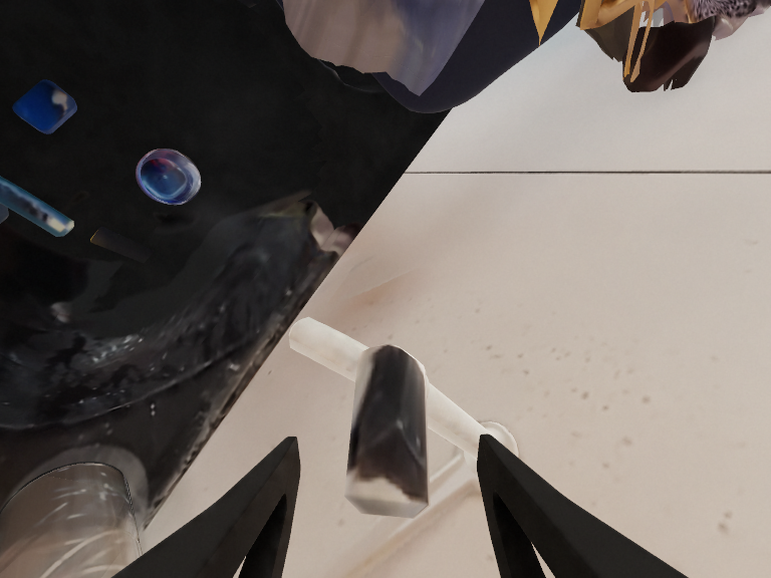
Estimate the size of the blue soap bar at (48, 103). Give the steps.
True size ≈ 5.1 cm
Edges: (29, 123), (62, 90)
Size in pixels = √((62 - 29)² + (123 - 90)²) = 47 px
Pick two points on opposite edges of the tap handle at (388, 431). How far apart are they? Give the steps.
True size ≈ 2.6 cm
Edges: (350, 431), (427, 431)
Size in pixels = 427 - 350 = 77 px
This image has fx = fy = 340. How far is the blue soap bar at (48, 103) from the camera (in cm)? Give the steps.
Distance from the camera = focal length × true size / size in pixels = 340 × 5.1 / 47 = 36.9 cm
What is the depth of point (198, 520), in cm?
6.2
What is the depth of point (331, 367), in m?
0.125
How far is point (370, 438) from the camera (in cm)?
9.8
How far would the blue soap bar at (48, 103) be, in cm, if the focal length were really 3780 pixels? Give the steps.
Distance from the camera = focal length × true size / size in pixels = 3780 × 5.1 / 47 = 410.2 cm
